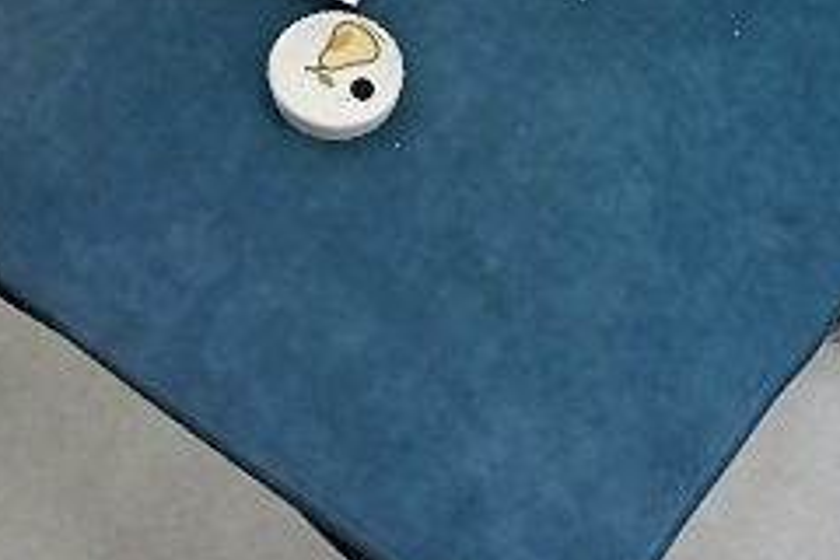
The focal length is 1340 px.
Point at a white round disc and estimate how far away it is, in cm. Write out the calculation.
Location: (344, 78)
Opposite edges: (269, 75), (401, 75)
Size in pixels = 401 - 269 = 132 px
Actual size ≈ 7.0 cm
Depth = focal length * actual size / size in pixels = 1340 * 7.0 / 132 = 71.1 cm
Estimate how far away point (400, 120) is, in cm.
72.4
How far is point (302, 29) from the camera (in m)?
0.722
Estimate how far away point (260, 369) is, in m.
0.656
